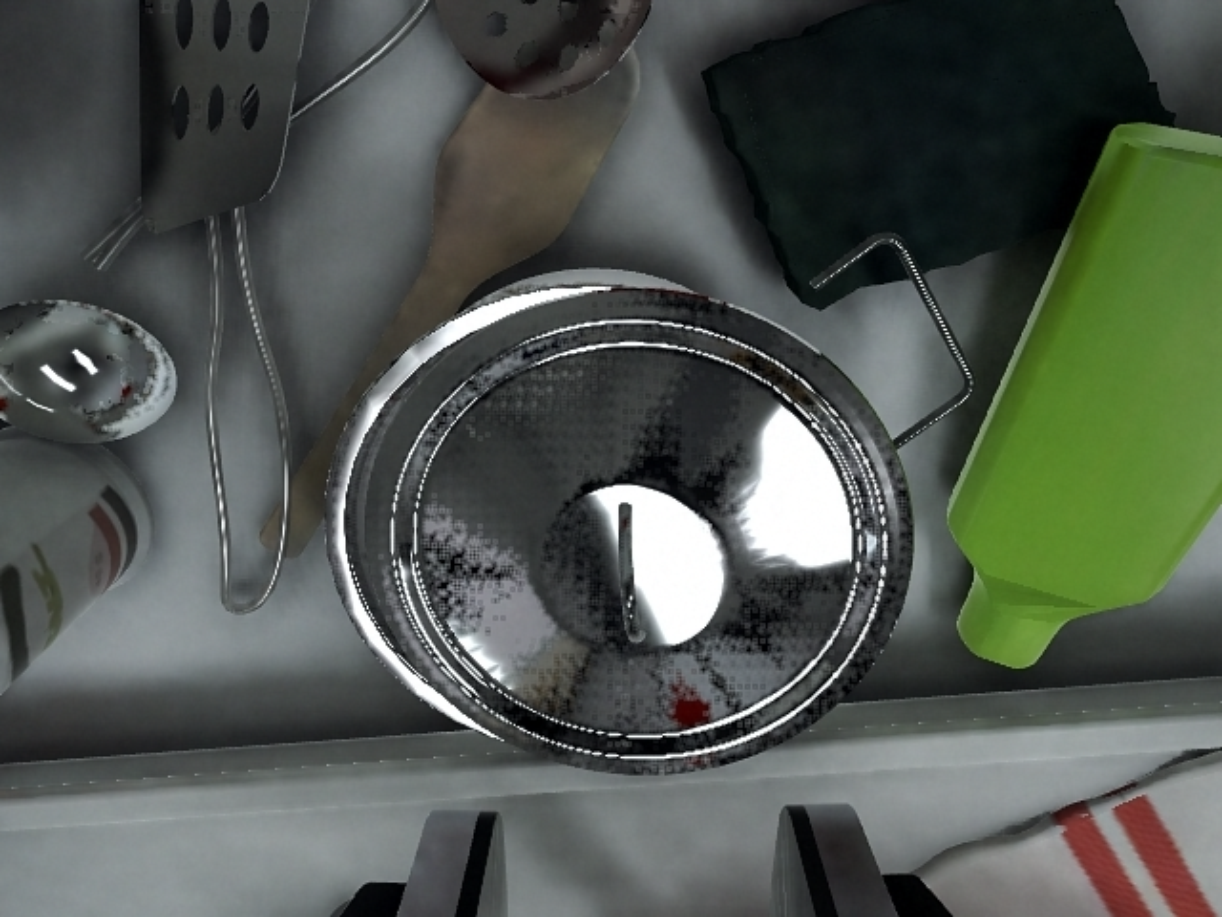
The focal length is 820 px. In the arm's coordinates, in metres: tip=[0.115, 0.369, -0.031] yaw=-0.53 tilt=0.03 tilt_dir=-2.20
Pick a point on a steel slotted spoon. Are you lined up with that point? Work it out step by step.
Steel slotted spoon: pixel (535, 77)
Spot straight below the gripper: (629, 586)
Gap right in the picture ≈ -0.018 m
Gap up in the picture ≈ 0.075 m
Picture right, in the arm's axes = (cos(yaw), sin(yaw)) = (cos(-0.53), sin(-0.53)) = (0.863, -0.506)
Picture up, in the arm's axes = (-sin(yaw), cos(yaw)) = (0.506, 0.863)
Move = gap right × picture right + gap up × picture up = -0.018 × (0.863, -0.506) + 0.075 × (0.506, 0.863) = (0.022, 0.074) m
New position = tip + move = (0.115, 0.369) + (0.022, 0.074) = (0.137, 0.443) m
Distance to move = √(0.022² + 0.074²) = 0.077 m
Lined up (within 0.02 m)? 0.077 ≥ 0.02, so no
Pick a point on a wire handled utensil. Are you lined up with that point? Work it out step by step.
Wire handled utensil: pixel (207, 163)
Spot straight below the gripper: (629, 586)
Gap right in the picture ≈ -0.078 m
Gap up in the picture ≈ 0.061 m
Picture right, in the arm's axes = (cos(yaw), sin(yaw)) = (cos(-0.53), sin(-0.53)) = (0.863, -0.506)
Picture up, in the arm's axes = (-sin(yaw), cos(yaw)) = (0.506, 0.863)
Move = gap right × picture right + gap up × picture up = -0.078 × (0.863, -0.506) + 0.061 × (0.506, 0.863) = (-0.036, 0.092) m
New position = tip + move = (0.115, 0.369) + (-0.036, 0.092) = (0.079, 0.461) m
Distance to move = √((-0.036)² + 0.092²) = 0.099 m
Lined up (within 0.02 m)? 0.099 ≥ 0.02, so no
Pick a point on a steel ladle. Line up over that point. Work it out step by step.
Steel ladle: pixel (96, 398)
Spot straight below the gripper: (629, 586)
Gap right in the picture ≈ -0.106 m
Gap up in the picture ≈ 0.018 m
Picture right, in the arm's axes = (cos(yaw), sin(yaw)) = (cos(-0.53), sin(-0.53)) = (0.863, -0.506)
Picture up, in the arm's axes = (-sin(yaw), cos(yaw)) = (0.506, 0.863)
Move = gap right × picture right + gap up × picture up = -0.106 × (0.863, -0.506) + 0.018 × (0.506, 0.863) = (-0.082, 0.069) m
New position = tip + move = (0.115, 0.369) + (-0.082, 0.069) = (0.033, 0.438) m
Distance to move = √((-0.082)² + 0.069²) = 0.107 m
Lined up already (within 0.02 m)? 0.107 ≥ 0.02, so no
